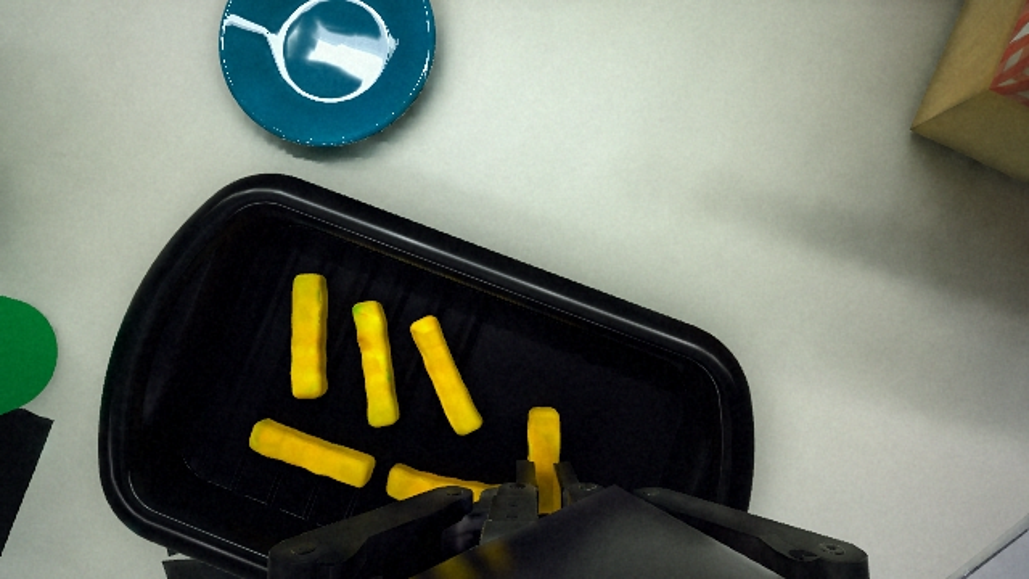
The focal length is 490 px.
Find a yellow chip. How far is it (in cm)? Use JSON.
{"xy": [370, 330], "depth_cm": 21.0}
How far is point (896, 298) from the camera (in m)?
0.222
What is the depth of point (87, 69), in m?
0.232
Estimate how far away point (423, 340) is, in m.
0.209
